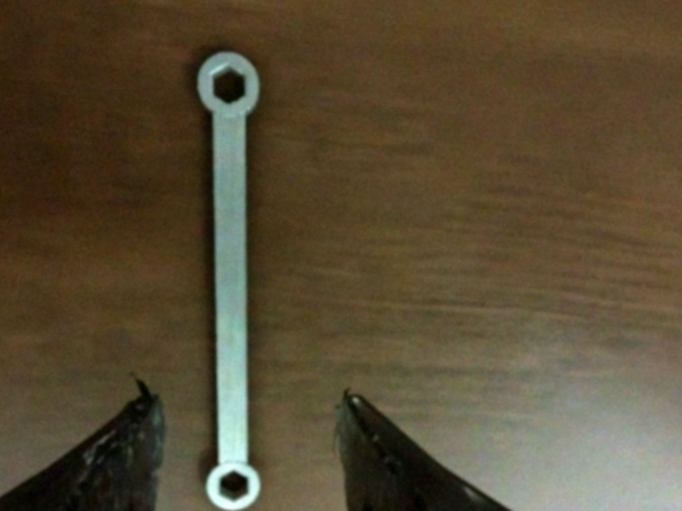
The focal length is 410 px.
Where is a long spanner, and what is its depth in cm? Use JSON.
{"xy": [229, 159], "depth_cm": 14.5}
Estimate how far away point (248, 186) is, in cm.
15.3
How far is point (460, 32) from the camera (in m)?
0.150
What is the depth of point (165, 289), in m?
0.156
